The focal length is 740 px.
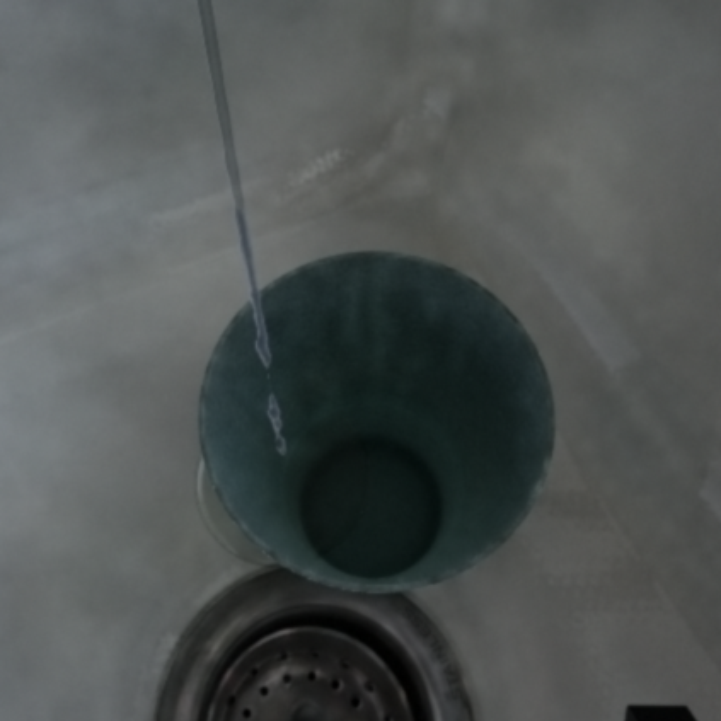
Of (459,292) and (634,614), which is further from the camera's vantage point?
(634,614)

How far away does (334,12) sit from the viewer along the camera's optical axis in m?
0.316

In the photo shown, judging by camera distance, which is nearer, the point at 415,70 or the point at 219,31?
the point at 219,31

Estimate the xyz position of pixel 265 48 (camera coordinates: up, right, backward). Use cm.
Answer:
(13.8, -4.2, -31.4)

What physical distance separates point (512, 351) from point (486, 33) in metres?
0.187

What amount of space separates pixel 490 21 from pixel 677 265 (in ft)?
0.442

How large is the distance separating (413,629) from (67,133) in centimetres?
24.6

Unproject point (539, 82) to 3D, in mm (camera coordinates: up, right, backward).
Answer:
(116, 75, -304)

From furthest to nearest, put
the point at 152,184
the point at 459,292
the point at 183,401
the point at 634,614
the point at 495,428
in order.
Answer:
the point at 152,184 → the point at 183,401 → the point at 634,614 → the point at 495,428 → the point at 459,292

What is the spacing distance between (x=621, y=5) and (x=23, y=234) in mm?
264

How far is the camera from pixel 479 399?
0.233 m

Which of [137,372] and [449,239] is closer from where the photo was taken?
[137,372]

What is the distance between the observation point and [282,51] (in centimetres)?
31.9

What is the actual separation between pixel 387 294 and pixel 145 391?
0.147m

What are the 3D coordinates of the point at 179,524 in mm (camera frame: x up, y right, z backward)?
(-65, -72, -296)

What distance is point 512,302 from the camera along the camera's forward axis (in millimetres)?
341

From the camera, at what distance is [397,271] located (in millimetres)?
208

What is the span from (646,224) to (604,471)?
0.101m

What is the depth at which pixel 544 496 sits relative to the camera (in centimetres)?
30.7

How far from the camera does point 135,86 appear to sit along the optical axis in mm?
300

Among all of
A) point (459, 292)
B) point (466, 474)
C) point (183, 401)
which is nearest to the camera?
point (459, 292)

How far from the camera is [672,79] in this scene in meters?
0.247

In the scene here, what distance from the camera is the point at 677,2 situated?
23.4cm
